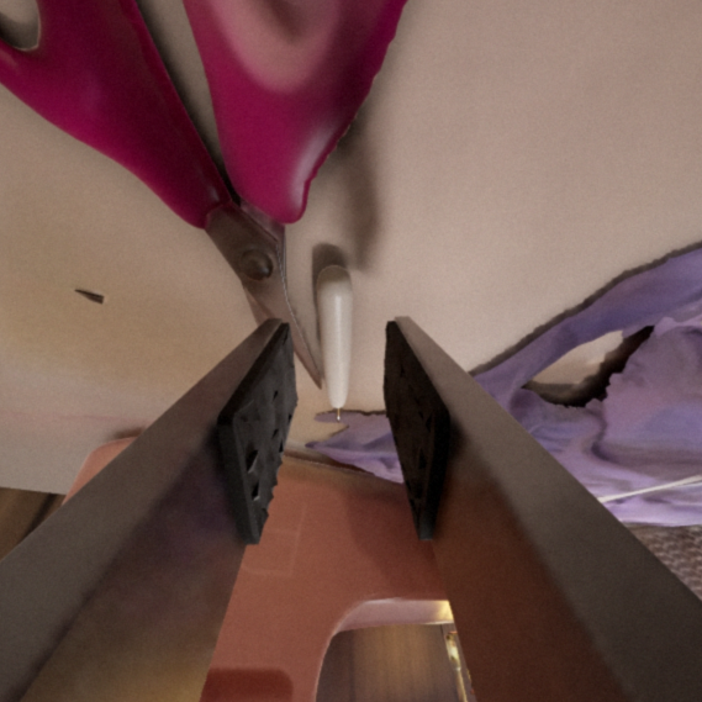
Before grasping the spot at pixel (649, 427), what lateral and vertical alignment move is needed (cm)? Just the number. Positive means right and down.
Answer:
[14.7, 5.2]
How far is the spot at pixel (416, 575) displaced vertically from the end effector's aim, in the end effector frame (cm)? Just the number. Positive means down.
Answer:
17.0
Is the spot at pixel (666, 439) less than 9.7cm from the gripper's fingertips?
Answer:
No.
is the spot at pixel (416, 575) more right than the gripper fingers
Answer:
Yes.
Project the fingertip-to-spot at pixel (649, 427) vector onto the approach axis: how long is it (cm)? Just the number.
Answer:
3.9
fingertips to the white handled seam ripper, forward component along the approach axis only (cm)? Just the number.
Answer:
2.1
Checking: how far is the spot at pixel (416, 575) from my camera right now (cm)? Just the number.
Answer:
19.0
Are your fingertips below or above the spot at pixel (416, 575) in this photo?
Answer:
Above.
